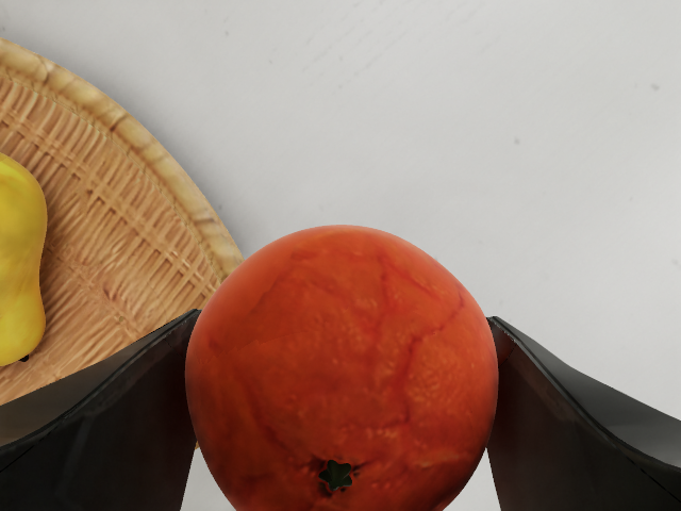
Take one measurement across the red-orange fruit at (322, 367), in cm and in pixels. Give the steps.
Actual size ≈ 5.9 cm
Edges: (185, 367), (497, 367)
Size in pixels = 497 - 185 = 312 px
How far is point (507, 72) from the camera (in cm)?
23.7
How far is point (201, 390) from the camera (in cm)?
10.8
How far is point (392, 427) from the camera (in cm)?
9.8
